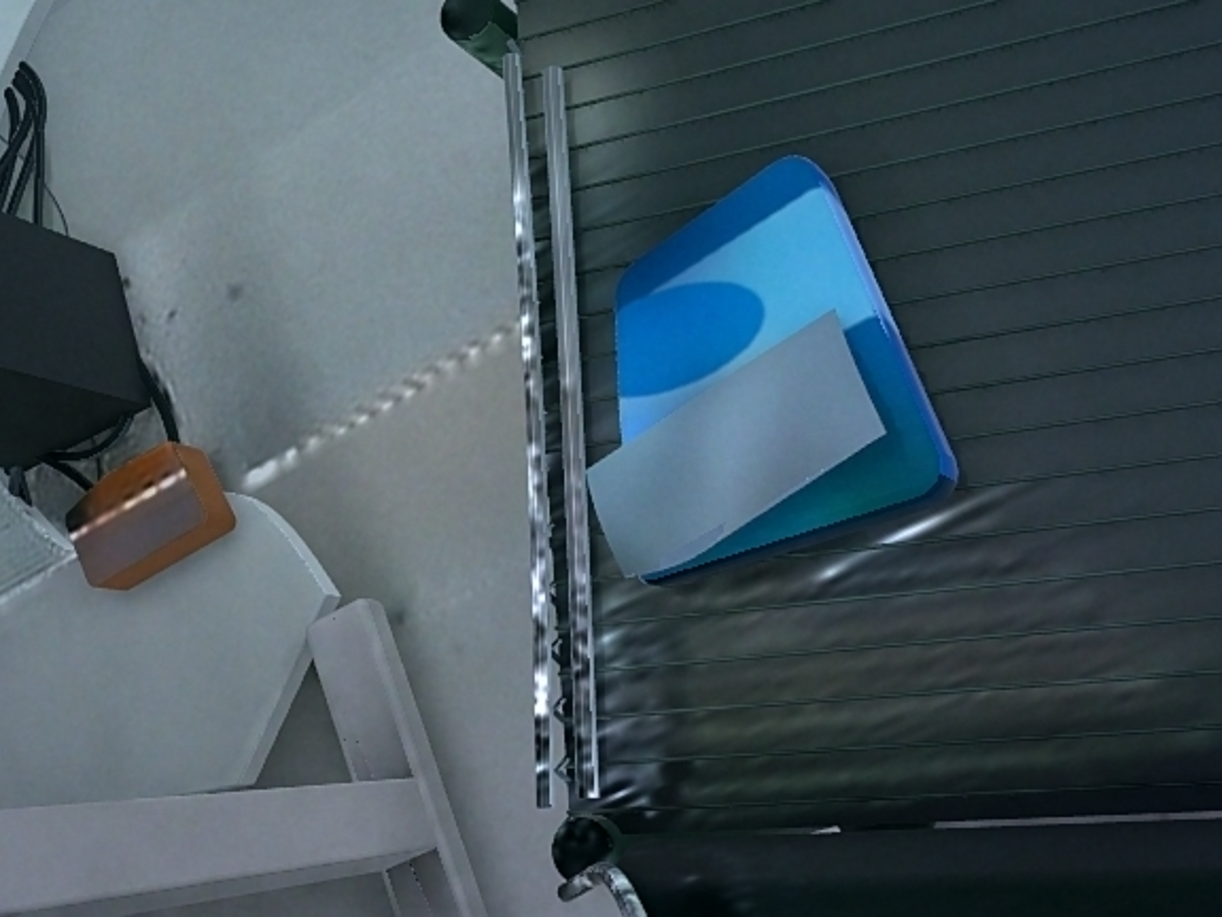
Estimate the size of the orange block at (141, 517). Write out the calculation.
Physical span ≈ 12.4 cm
Edges: (76, 555), (215, 476)
Span in the image = √((215 − 76)² + (555 − 476)²) = 160 px
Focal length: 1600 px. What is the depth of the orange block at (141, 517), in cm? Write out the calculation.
Distance from the camera = focal length × physical span ÷ span in the image = 1600 × 12.4 ÷ 160 = 124.0 cm
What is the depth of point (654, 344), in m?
0.575
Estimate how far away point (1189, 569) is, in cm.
51.1
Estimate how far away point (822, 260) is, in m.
0.551
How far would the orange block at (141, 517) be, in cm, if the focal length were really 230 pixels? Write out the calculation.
Distance from the camera = focal length × physical span ÷ span in the image = 230 × 12.4 ÷ 160 = 17.8 cm
